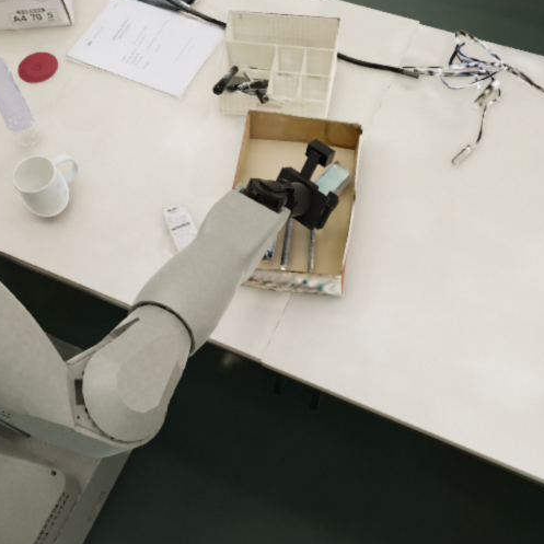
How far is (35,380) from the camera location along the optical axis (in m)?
0.65

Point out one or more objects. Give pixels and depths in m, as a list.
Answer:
- lavender water bottle (10, 101): 1.256 m
- white mug (38, 177): 1.301 m

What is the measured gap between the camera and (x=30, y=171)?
4.180 feet

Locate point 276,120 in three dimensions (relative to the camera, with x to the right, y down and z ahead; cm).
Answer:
(0.8, -29.4, 131.6)

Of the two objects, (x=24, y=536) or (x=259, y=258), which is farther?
(x=24, y=536)

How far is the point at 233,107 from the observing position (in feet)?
4.52

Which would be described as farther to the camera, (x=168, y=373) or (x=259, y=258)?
(x=259, y=258)

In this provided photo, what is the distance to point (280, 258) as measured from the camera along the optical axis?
123.6cm

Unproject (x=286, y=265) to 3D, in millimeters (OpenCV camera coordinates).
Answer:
(25, -12, 1217)

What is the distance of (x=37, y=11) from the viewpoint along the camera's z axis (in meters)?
1.48

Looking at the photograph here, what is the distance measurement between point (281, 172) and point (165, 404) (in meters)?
0.55

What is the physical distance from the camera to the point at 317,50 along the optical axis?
1339 millimetres

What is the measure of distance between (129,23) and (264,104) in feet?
1.49

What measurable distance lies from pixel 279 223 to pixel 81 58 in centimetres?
75.8

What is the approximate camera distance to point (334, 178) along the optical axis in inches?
49.95

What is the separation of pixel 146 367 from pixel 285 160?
70.7 cm

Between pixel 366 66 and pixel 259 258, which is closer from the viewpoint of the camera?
pixel 259 258

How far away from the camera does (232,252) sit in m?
0.91
